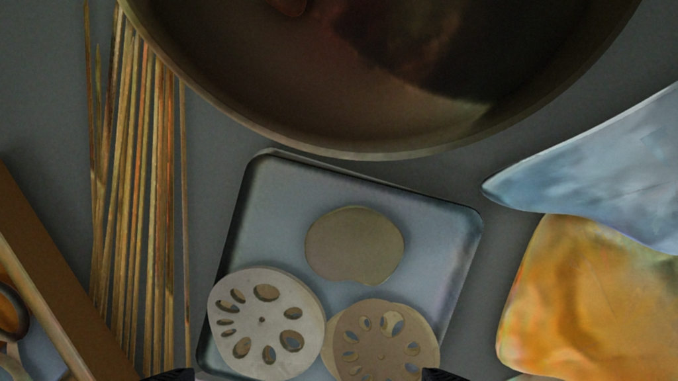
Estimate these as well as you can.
Horizontally, the scissors are offset from the gripper to the left.
Only counting the approach direction, the scissors are forward of the fingertip plane by 9.9 cm.
Considering the surface at x=145, y=34 and the surface at x=247, y=369, the one nearest the gripper tips turns out to be the surface at x=247, y=369.
In the plane at right angles to the fingers, the tool must move to align with the surface at x=230, y=8 by 5.0 cm left and 16.3 cm up.
Along where the gripper points, the separation between its tips and the surface at x=230, y=8 is 9.5 cm.
